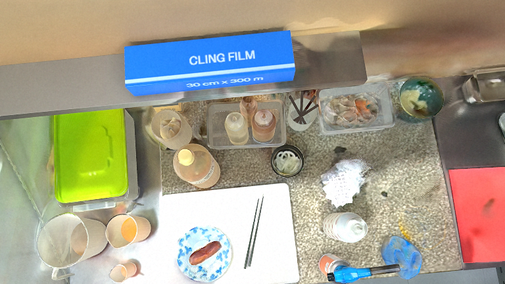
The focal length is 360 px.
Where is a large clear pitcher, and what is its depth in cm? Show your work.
Location: (66, 233)
Opposite edges: (49, 219), (84, 259)
Size in pixels = sqrt((84 - 49)^2 + (259 - 219)^2) = 53 px
True size: about 14.6 cm
Distance = focal length * true size / size in pixels = 360 * 14.6 / 53 = 99.2 cm
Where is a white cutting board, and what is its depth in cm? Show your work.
Location: (237, 205)
Opposite edges: (163, 245), (293, 232)
Size in pixels = sqrt((293 - 163)^2 + (245 - 232)^2) = 131 px
True size: about 40.1 cm
Distance = focal length * true size / size in pixels = 360 * 40.1 / 131 = 110.2 cm
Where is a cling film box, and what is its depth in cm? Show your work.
Location: (169, 60)
Opposite edges: (124, 71), (293, 55)
Size in pixels = sqrt((293 - 124)^2 + (71 - 55)^2) = 170 px
True size: about 36.1 cm
Distance = focal length * true size / size in pixels = 360 * 36.1 / 170 = 76.4 cm
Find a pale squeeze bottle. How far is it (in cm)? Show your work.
Location: (233, 121)
Opposite edges: (225, 130), (247, 127)
Size in pixels = sqrt((247 - 225)^2 + (130 - 127)^2) = 22 px
True size: about 6.3 cm
Distance = focal length * true size / size in pixels = 360 * 6.3 / 22 = 103.1 cm
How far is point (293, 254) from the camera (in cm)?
108.2
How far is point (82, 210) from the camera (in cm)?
103.8
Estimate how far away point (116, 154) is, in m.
1.058
